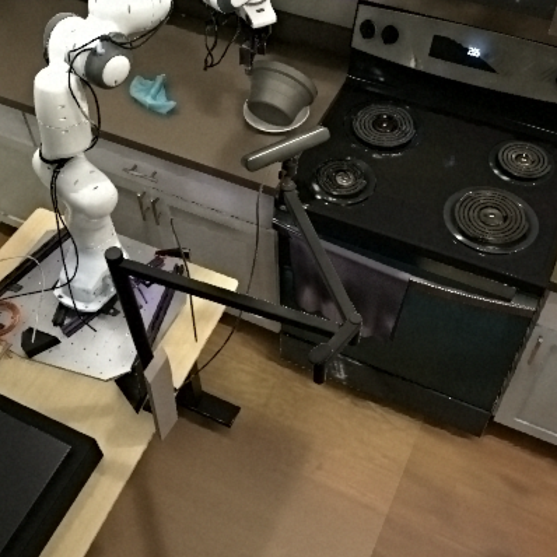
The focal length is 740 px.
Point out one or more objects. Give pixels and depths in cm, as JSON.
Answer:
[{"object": "counter drawer", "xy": [202, 192], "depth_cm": 226.4}, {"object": "grey round container", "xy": [276, 101], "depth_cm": 207.7}]

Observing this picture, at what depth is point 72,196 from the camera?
1.661 m

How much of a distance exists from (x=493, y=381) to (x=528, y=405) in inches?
6.74

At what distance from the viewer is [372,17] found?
2.157m

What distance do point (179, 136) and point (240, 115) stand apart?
0.200 m

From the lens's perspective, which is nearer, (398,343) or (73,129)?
(73,129)

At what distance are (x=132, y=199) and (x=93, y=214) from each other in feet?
2.768

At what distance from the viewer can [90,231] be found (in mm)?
1801

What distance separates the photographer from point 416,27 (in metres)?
2.106

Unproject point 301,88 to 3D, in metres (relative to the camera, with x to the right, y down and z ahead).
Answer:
(0.066, -0.545, 2.095)

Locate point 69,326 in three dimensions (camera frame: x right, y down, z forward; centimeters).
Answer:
(-54.3, 12.4, 191.8)

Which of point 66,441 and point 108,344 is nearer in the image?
point 66,441

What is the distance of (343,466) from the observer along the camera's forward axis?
2.549m

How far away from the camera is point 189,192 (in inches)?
90.31

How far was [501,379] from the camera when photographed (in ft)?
7.404

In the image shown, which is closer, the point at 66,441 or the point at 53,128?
the point at 53,128

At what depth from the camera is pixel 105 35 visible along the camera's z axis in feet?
4.731

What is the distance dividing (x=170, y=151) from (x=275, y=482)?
1.157 meters
